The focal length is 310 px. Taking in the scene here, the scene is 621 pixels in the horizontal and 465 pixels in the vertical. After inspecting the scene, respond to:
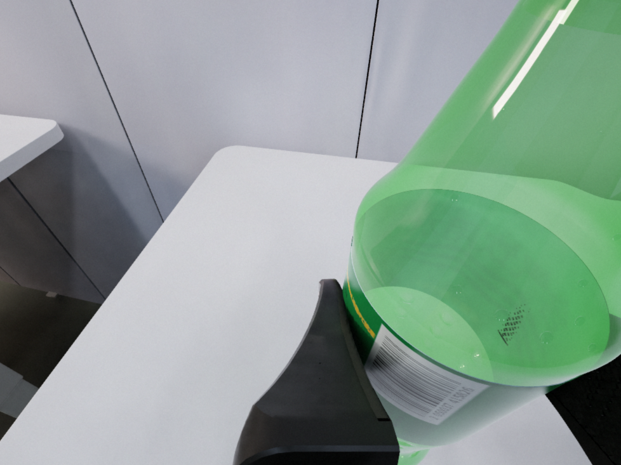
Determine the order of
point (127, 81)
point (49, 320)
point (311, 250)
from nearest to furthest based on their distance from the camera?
point (311, 250), point (127, 81), point (49, 320)

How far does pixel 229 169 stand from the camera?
17.33 inches

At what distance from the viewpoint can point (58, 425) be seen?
0.22 meters

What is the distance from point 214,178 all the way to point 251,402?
29.0 cm

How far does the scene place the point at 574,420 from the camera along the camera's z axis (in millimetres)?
96

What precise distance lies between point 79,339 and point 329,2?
420 millimetres

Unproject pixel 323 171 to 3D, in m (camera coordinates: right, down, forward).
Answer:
(0.016, -0.089, 0.441)

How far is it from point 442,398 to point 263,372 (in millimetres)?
202

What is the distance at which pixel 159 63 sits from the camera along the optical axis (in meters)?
0.41

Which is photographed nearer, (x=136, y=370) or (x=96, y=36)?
(x=136, y=370)

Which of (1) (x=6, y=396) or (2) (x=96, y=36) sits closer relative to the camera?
(2) (x=96, y=36)

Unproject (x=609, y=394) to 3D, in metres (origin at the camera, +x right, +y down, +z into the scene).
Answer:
(0.074, 0.040, 0.086)

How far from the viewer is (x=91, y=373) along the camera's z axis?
247 mm

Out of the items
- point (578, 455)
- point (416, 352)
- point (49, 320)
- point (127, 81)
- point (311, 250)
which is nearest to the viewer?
point (416, 352)

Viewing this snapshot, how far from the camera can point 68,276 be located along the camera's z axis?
99.5 cm

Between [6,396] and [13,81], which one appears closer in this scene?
[13,81]

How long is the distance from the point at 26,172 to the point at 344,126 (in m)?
0.72

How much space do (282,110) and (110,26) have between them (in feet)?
0.84

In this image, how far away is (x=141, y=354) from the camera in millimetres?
259

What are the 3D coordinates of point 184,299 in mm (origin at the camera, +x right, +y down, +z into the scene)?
(-123, 63, 295)

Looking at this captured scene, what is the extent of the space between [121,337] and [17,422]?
0.08 meters

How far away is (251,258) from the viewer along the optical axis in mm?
332

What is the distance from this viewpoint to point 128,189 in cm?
61.4
